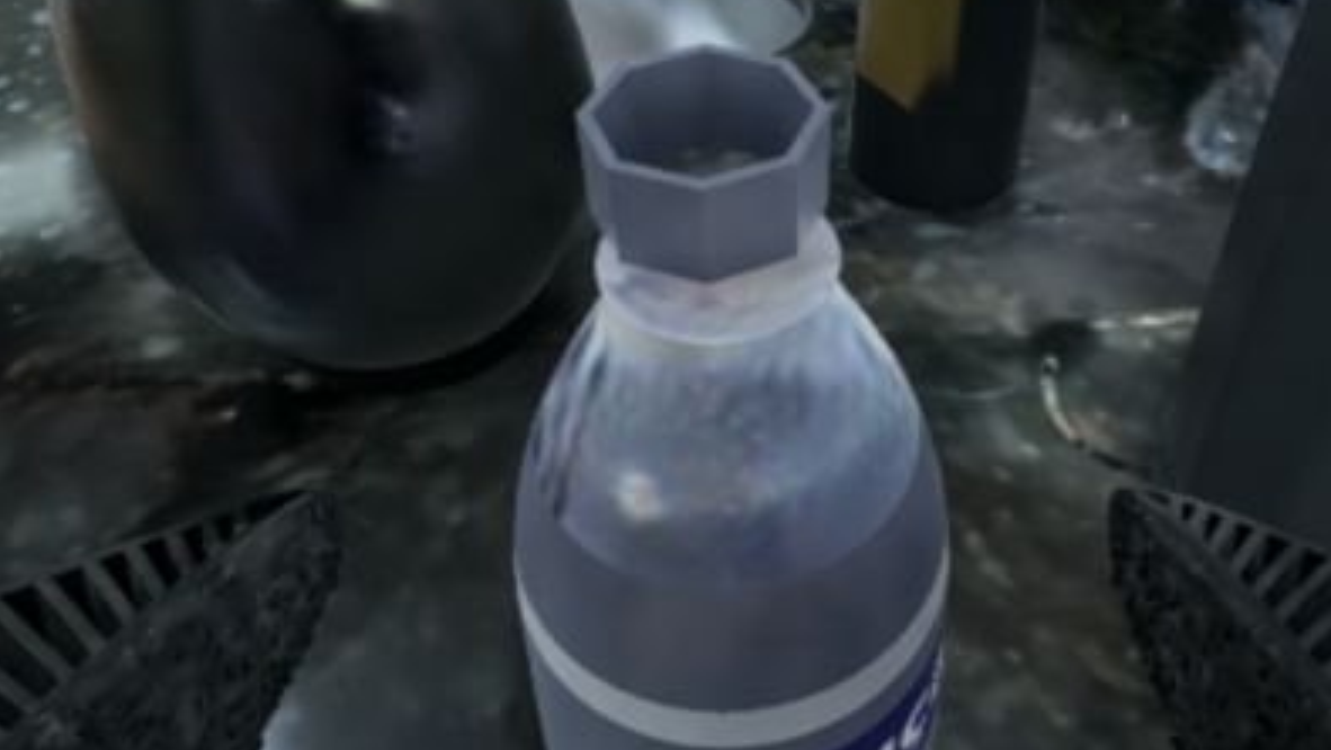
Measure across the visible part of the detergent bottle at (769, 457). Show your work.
True size ≈ 4.5 cm
Opposite edges: (524, 457), (935, 457)
Apparent size = 935 - 524 = 411 px
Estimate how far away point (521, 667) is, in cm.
28.8
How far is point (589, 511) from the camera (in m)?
0.115
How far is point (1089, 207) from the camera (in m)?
0.429
